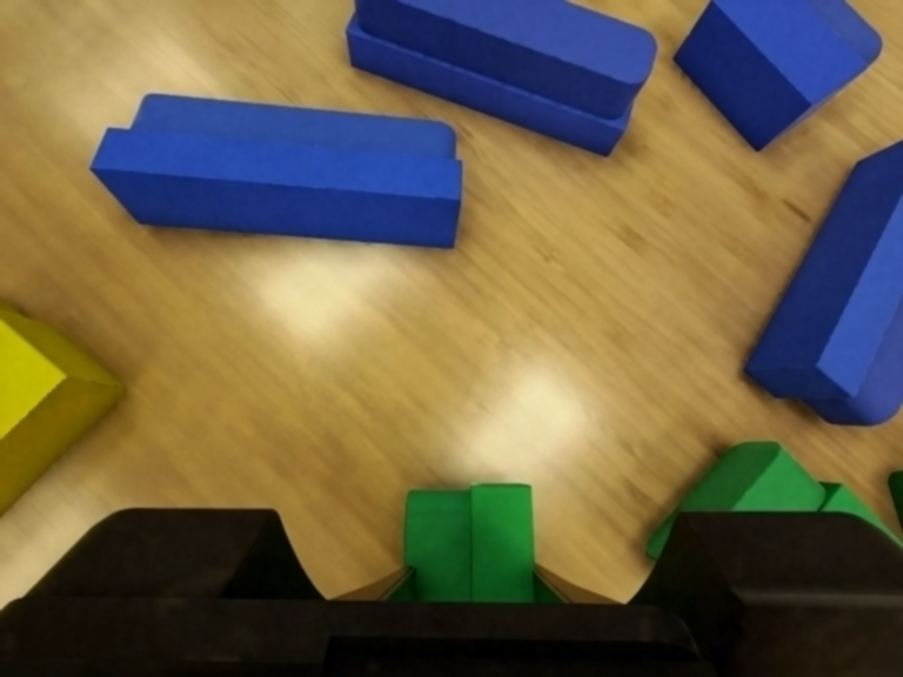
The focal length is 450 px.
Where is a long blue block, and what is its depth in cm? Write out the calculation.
Pixel: (328, 188)
Endpoints: (95, 154), (461, 187)
Size in pixels = sqrt((461 - 95)**2 + (187 - 154)**2) = 367 px
True size ~ 12.7 cm
Distance = focal length * true size / size in pixels = 450 * 12.7 / 367 = 15.6 cm
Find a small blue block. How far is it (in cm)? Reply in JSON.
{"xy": [818, 45], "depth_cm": 19.4}
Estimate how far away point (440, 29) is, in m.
0.178
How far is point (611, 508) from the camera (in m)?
0.173
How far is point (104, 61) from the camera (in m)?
0.201
